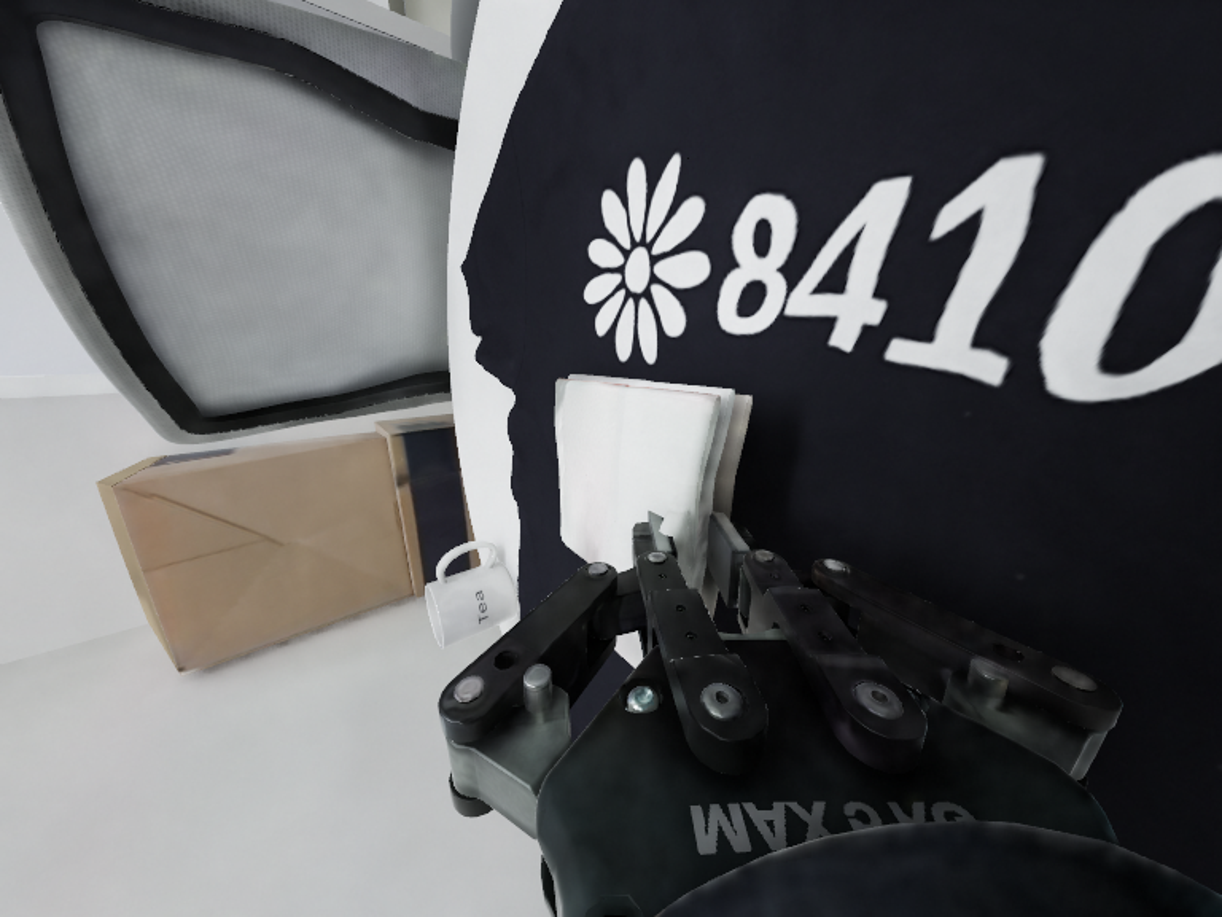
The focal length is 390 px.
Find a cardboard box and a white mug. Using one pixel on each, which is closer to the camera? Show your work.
Cardboard box: pixel (272, 522), depth ~ 105.9 cm
White mug: pixel (454, 596), depth ~ 48.2 cm
Comparison: 48.2 < 105.9
Closer to the camera: white mug
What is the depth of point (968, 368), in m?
0.124
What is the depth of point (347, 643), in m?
1.126
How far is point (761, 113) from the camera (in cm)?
16.0
